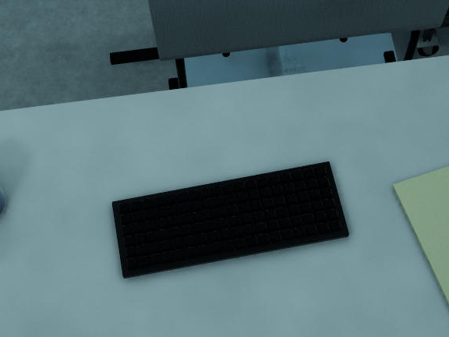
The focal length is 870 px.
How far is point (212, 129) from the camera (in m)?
1.468
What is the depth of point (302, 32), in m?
1.843
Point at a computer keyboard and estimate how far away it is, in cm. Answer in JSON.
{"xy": [149, 227], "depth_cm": 137.9}
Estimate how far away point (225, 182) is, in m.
1.411
